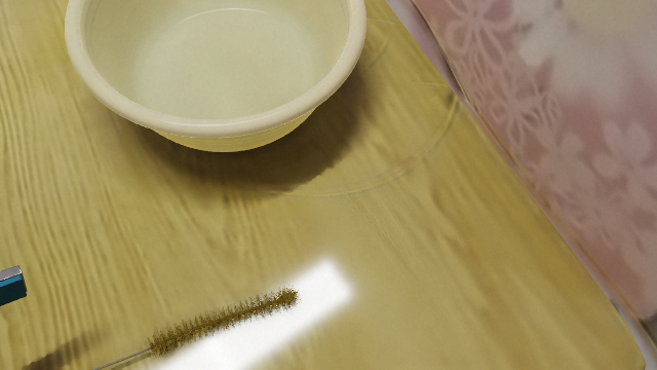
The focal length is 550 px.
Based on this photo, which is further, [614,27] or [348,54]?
[348,54]

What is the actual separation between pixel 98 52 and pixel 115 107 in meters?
0.080

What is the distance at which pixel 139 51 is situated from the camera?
0.494 meters

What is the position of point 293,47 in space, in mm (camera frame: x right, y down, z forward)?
(-33, -127, 512)

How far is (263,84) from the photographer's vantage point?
1.608ft

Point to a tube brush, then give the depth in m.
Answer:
(180, 333), 0.381 m

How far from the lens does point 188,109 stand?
0.473 m

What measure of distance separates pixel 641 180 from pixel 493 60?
0.148 meters

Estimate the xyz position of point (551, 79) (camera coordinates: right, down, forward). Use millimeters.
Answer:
(160, -75, 397)

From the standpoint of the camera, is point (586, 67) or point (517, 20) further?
point (517, 20)

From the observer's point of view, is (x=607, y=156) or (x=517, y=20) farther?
(x=517, y=20)

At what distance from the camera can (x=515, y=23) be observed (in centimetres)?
41.0

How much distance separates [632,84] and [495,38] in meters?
0.125

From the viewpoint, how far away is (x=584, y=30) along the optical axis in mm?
354

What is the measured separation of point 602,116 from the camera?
1.214 feet

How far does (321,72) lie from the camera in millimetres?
494

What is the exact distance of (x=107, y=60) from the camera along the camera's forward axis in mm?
447

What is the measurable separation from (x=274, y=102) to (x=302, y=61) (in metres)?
0.052
